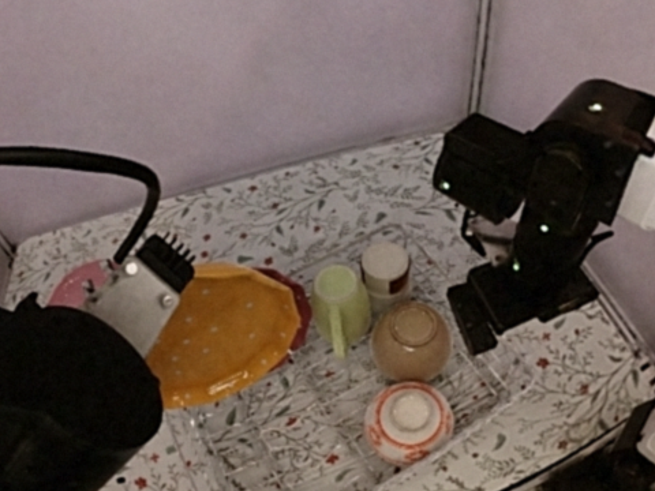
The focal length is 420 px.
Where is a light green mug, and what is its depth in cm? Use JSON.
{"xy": [337, 319], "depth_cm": 50.0}
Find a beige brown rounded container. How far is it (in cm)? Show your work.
Position in the image: (412, 330)
Endpoints: (369, 342), (453, 342)
Apparent size = 453 − 369 = 84 px
True size ≈ 11.0 cm
Distance from the camera = focal length × true size ÷ apparent size = 420 × 11.0 ÷ 84 = 55.0 cm
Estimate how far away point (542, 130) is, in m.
0.22
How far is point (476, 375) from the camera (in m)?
0.54
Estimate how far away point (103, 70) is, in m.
0.63
